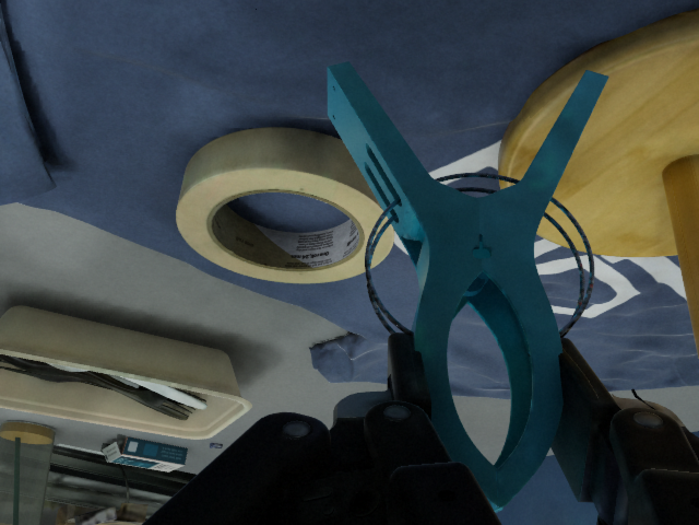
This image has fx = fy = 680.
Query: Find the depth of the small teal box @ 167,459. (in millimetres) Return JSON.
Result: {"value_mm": 895}
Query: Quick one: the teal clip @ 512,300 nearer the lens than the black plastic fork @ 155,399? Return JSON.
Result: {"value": true}
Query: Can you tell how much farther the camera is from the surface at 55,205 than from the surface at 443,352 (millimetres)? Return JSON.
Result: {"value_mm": 232}
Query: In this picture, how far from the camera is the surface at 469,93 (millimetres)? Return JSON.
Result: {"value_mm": 288}
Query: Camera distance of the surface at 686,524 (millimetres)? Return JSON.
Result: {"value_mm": 89}
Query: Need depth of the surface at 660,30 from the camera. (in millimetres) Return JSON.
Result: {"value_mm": 245}
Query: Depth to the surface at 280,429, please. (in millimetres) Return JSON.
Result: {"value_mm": 117}
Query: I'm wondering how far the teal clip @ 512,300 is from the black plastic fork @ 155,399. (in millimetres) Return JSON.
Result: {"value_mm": 519}
